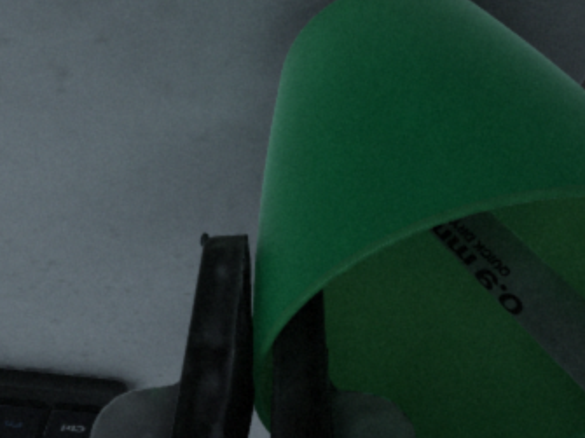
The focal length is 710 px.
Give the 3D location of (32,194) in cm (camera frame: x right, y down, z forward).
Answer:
(-6.9, -0.7, 19.1)

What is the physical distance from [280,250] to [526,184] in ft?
0.122

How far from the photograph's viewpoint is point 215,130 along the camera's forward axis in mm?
183

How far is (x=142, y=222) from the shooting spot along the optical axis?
0.204 m

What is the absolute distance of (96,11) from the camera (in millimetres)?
154

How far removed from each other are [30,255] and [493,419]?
136mm

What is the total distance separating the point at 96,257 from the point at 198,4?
9.0cm

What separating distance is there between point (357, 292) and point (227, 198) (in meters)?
0.057

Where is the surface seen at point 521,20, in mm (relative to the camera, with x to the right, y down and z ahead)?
(55, -48, 169)

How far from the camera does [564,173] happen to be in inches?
3.46

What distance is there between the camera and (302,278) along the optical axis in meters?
0.096

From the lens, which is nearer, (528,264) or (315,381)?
(315,381)

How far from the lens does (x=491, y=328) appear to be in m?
0.156

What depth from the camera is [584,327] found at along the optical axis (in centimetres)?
12.2

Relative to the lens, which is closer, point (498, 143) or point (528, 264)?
point (498, 143)

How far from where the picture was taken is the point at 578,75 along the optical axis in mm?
184

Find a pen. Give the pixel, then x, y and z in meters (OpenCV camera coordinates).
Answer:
(491, 243), at (0.036, 0.004, 0.130)

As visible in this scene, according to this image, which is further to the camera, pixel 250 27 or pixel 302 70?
pixel 250 27
